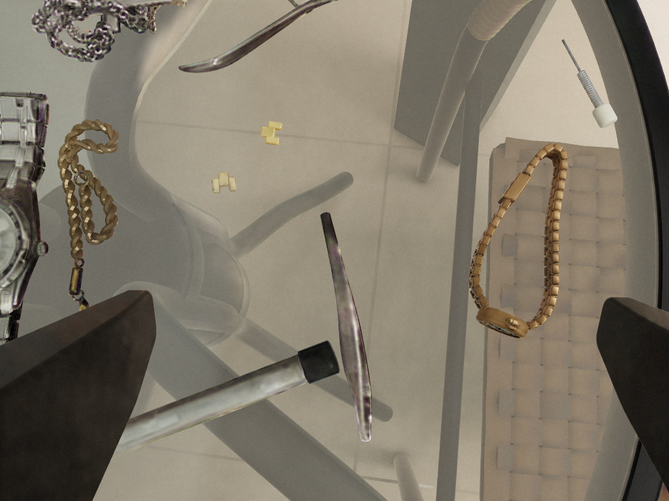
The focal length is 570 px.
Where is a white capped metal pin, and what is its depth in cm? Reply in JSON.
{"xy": [606, 114], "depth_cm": 25.3}
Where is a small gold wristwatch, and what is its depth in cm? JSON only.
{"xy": [520, 181], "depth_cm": 24.1}
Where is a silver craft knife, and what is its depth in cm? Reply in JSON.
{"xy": [306, 368], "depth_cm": 23.5}
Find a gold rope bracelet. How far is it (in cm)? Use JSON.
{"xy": [74, 289], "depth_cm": 25.5}
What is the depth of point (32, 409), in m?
0.073
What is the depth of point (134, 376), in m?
0.101
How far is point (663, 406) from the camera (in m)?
0.091
